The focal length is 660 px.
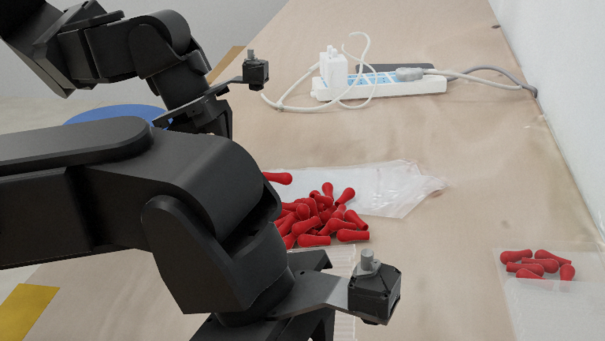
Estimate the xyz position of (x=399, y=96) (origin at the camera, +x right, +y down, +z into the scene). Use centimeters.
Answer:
(17.5, -13.3, 119.0)

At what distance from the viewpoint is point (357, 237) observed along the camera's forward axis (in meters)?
0.759

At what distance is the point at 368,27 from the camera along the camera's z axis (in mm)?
1633

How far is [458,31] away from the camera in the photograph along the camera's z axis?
1.580 metres

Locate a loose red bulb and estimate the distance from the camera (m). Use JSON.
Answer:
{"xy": [319, 241], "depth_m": 0.751}

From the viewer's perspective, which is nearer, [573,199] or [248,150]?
[573,199]

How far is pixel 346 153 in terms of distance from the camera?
980mm

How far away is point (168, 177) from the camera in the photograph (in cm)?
38.0

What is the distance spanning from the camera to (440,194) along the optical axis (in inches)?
33.88

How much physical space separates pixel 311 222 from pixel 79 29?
0.356 m

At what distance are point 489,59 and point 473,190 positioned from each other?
1.937 feet

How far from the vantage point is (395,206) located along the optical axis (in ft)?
2.724

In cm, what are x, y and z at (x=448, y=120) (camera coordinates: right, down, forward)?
(24.0, -8.2, 108.5)

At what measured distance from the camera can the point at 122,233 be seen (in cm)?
42.0

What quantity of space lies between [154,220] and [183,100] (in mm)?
391

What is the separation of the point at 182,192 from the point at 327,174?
55.0 cm

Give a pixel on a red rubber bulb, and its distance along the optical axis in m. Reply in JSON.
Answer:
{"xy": [317, 197], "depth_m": 0.792}

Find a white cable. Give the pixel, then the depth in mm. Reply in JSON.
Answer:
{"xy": [328, 105], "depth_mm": 1124}

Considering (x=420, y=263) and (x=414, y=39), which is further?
(x=414, y=39)

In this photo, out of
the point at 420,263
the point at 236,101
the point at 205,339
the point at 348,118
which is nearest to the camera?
the point at 205,339
